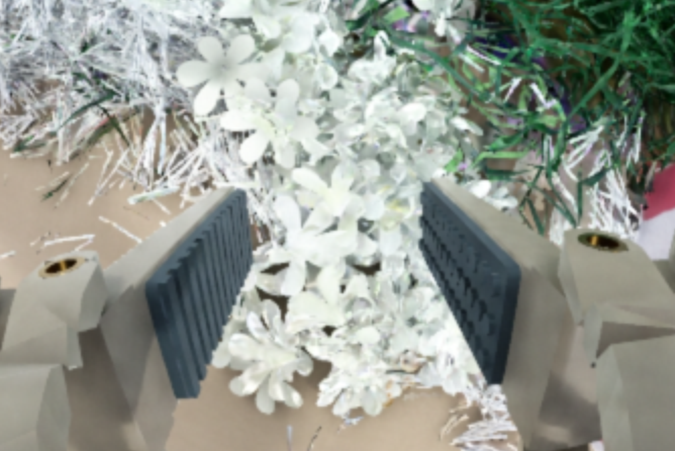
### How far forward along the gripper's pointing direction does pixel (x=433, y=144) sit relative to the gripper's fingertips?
Only counting the approach direction, pixel (x=433, y=144) is forward of the fingertip plane by 44 millimetres.

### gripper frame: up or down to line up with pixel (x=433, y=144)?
For pointing at pixel (x=433, y=144), the required vertical shift in the tool frame is up.

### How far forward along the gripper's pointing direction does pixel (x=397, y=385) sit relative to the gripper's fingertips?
Only counting the approach direction, pixel (x=397, y=385) is forward of the fingertip plane by 33 millimetres.

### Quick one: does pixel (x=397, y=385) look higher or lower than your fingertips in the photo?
In the photo, pixel (x=397, y=385) appears lower than the fingertips.

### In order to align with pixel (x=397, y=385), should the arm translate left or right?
To center on pixel (x=397, y=385), the arm must translate right.

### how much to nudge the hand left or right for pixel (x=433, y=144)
The sideways correction needed to align the end effector with pixel (x=433, y=144) is 35 millimetres to the right.

